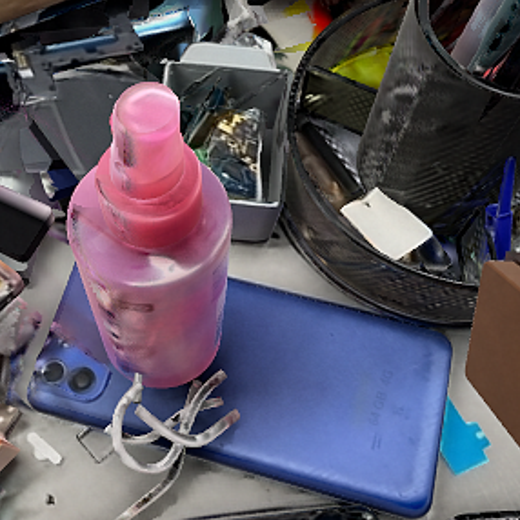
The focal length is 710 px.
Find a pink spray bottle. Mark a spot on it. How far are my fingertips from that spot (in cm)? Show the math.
Where the fingertips would meet: at (156, 311), depth ≈ 8.5 cm
Pink spray bottle: at (155, 290), depth ≈ 19.8 cm
Ahead = object depth − fingertip depth = 19.8 − 8.5 = 11.3 cm
Right of the fingertips ≈ -0.3 cm
Down from the fingertips ≈ 0.2 cm
Straight-line distance = √(ahead² + right² + down²) = √(11.3² + (-0.3)² + 0.2²) = 11.3 cm
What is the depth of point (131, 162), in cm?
16.8
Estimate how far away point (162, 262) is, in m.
0.196
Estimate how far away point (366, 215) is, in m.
0.303
